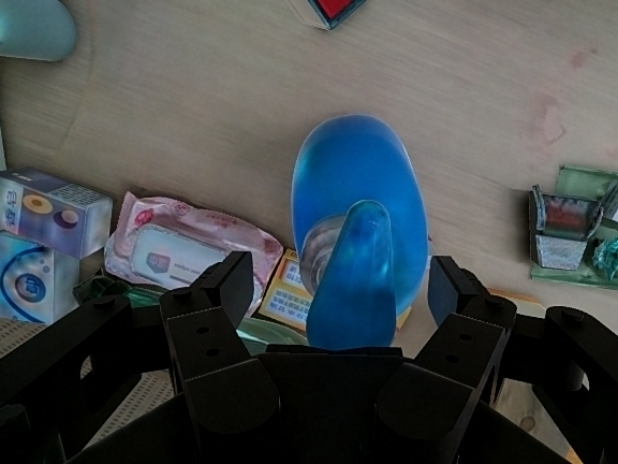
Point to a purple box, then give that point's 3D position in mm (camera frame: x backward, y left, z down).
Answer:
[63,217], at (-370, 228, -14)

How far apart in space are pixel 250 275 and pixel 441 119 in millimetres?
279

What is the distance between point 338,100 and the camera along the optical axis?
1.156ft

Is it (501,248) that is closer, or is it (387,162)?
(387,162)

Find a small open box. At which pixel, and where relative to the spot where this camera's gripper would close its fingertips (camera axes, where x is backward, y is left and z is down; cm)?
(554,215), offset (-18.2, -22.3, -3.3)

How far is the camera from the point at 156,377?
1331 millimetres

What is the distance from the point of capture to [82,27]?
362 mm

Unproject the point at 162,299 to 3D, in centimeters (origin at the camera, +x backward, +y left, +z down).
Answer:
(-10.6, 4.0, 1.9)

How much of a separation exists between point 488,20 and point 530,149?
0.126 m

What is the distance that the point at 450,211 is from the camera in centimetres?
37.0

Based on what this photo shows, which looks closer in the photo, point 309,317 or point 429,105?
point 309,317

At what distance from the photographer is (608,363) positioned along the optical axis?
2.82 inches

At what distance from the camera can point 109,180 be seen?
40.2 centimetres

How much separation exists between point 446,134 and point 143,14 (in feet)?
0.997

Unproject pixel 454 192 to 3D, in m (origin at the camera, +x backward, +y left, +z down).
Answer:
(-0.364, -0.150, -0.040)

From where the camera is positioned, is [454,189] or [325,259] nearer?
[325,259]

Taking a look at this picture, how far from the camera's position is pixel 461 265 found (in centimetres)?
38.5

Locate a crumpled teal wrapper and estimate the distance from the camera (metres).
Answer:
[612, 250], 0.339 metres

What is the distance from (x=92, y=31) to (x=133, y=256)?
0.696 ft

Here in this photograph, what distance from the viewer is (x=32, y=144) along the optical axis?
0.400 metres
